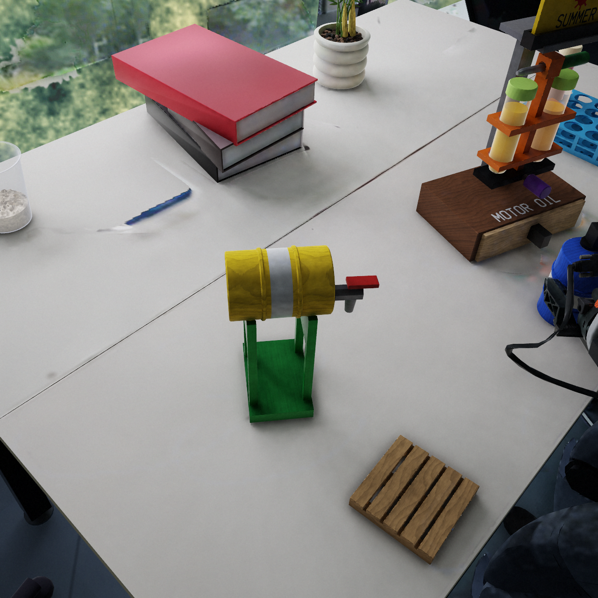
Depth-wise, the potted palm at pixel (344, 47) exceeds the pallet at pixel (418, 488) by 48.5 cm.
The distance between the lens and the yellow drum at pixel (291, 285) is 50.4 cm.
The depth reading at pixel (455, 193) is 79.8 cm.
